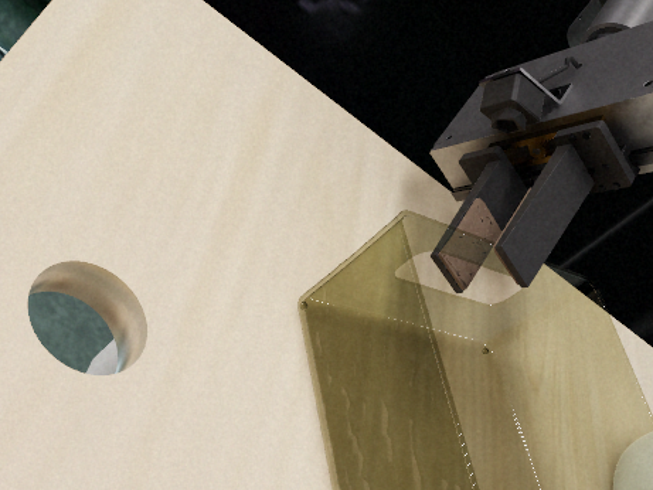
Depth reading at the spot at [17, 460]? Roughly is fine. about 0.28 m
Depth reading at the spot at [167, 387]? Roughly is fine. about 0.34 m
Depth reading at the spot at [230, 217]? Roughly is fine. about 0.42 m
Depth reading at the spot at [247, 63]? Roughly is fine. about 0.50 m
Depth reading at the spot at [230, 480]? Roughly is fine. about 0.33 m
